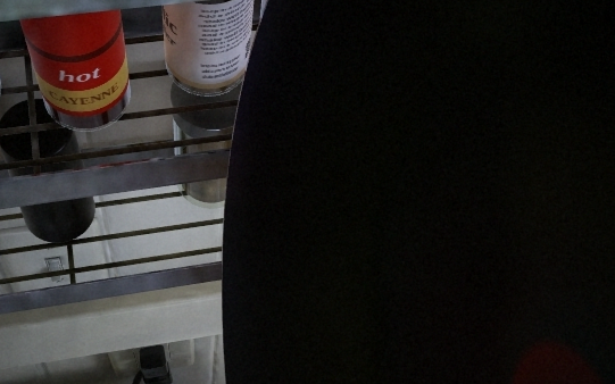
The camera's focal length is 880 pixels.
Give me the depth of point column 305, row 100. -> 275 millimeters.
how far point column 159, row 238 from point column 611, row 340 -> 485 millimeters.
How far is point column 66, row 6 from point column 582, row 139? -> 163 millimeters.
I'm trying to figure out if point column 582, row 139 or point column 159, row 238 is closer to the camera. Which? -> Point column 582, row 139.
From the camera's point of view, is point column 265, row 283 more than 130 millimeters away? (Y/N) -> Y.
